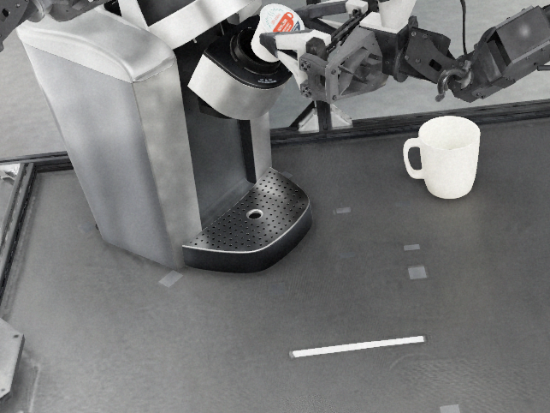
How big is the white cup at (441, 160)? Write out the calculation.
True size ≈ 10.8 cm
Edges: (441, 116), (441, 197)
Apparent size = 197 - 116 = 81 px
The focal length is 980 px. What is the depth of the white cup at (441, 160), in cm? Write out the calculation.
Depth = focal length · true size / apparent size = 980 · 10.8 / 81 = 130.7 cm
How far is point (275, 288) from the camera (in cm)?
117.6
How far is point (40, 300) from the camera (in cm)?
117.8
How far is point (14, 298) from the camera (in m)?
1.183
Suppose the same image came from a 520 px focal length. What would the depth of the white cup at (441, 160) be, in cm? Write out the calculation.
Depth = focal length · true size / apparent size = 520 · 10.8 / 81 = 69.3 cm
